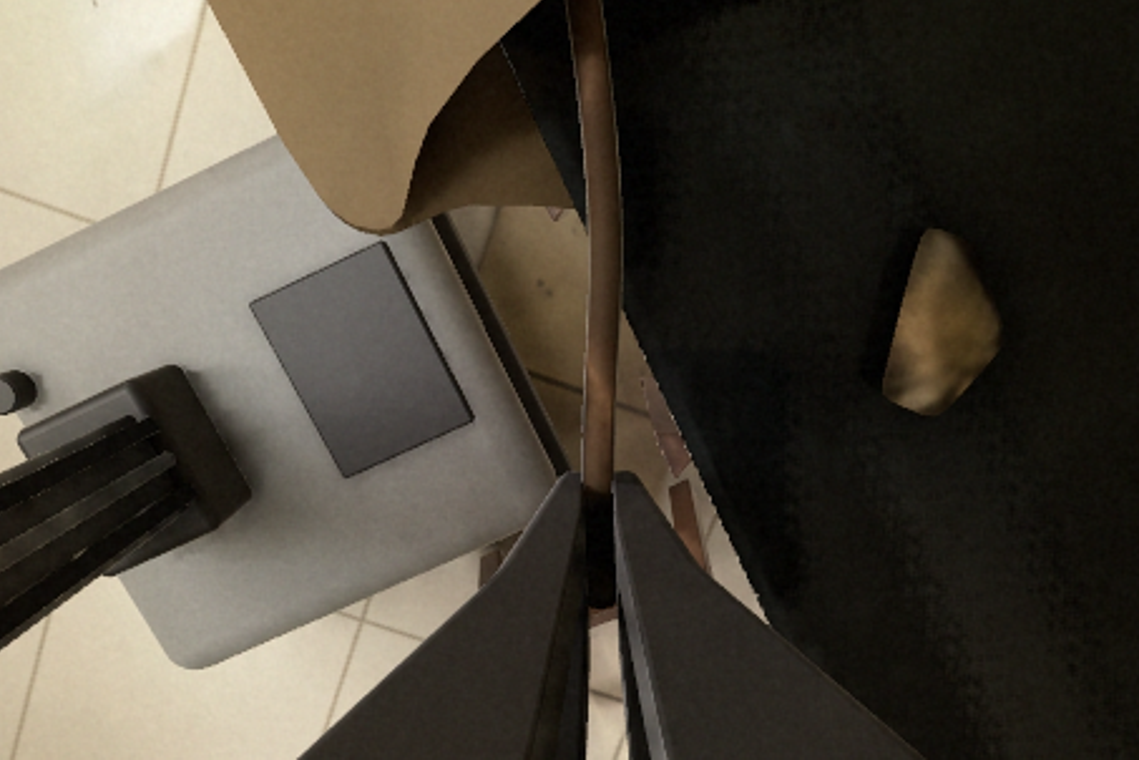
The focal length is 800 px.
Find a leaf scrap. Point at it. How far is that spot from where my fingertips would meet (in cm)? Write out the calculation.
Where the fingertips would meet: at (599, 504), depth ≈ 11.7 cm
Leaf scrap: at (941, 335), depth ≈ 11.0 cm
Forward = object depth − fingertip depth = 11.0 − 11.7 = -0.7 cm
Right of the fingertips ≈ 4.7 cm
Down from the fingertips ≈ -2.5 cm
Total distance = √(forward² + right² + down²) = √((-0.7)² + 4.7² + (-2.5)²) = 5.4 cm
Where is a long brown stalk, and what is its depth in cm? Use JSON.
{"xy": [597, 330], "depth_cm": 10.2}
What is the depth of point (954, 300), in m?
0.109
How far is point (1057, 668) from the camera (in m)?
0.127
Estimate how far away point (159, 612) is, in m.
0.845
